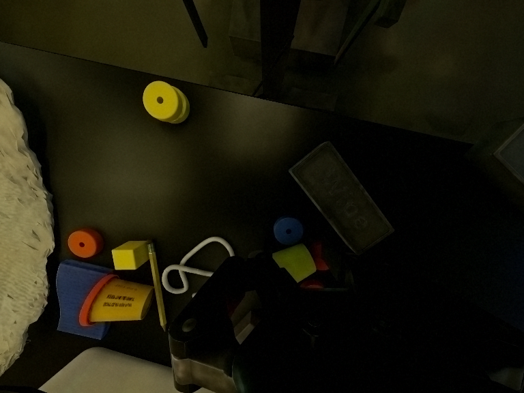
- Planning a pinch grasp: is the grey block at (318,177) narrower than the 8 centimeters finger gap? Write 1 for yes and 0 for no.
- 1
- How wide must the gripper open to fit around the blue disc at (294,225) (cm)? No need to be exact. Reply in plain English.
- Maybe 4 centimeters.
- What's the length of the vector from the yellow disc at (158,103) to the blue disc at (294,225) (cm)? No need to be exact. Reply in plain English.
- Close to 20 centimeters.
- Actual length of the grey block at (318,177), please. (in cm) No need to be exact. Reply in plain English.
- Approximately 13 centimeters.
